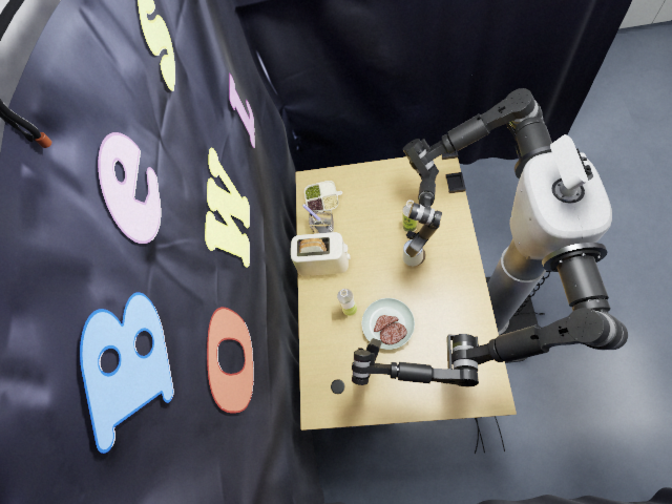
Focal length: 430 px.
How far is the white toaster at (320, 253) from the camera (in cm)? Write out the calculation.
Physical size ≈ 24.0 cm
Opposite edges: (290, 256), (347, 252)
Apparent size = √((347 − 290)² + (256 − 252)²) = 57 px
Distance = focal length × physical size ÷ apparent size = 430 × 24.0 ÷ 57 = 181.1 cm
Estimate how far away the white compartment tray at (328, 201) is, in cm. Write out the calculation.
Physical size ≈ 16.7 cm
Opposite edges: (304, 195), (337, 195)
Apparent size = 337 − 304 = 33 px
Distance = focal length × physical size ÷ apparent size = 430 × 16.7 ÷ 33 = 217.6 cm
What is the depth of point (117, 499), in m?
0.708
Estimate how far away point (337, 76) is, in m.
2.292
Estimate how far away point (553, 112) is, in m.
2.620
